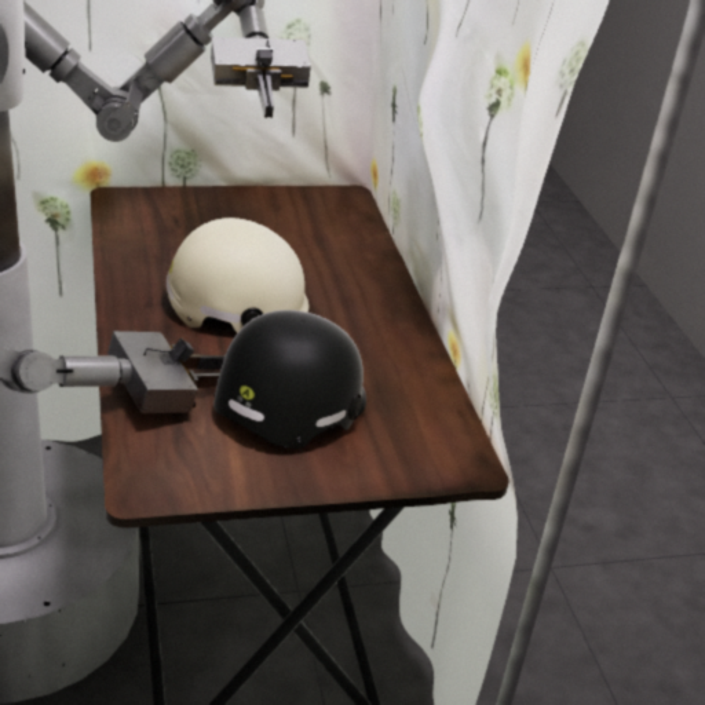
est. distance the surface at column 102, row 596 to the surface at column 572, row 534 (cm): 117
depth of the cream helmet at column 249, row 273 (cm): 187
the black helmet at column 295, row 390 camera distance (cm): 163
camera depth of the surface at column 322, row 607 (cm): 240
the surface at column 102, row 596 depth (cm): 205
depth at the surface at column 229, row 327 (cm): 194
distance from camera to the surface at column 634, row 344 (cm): 339
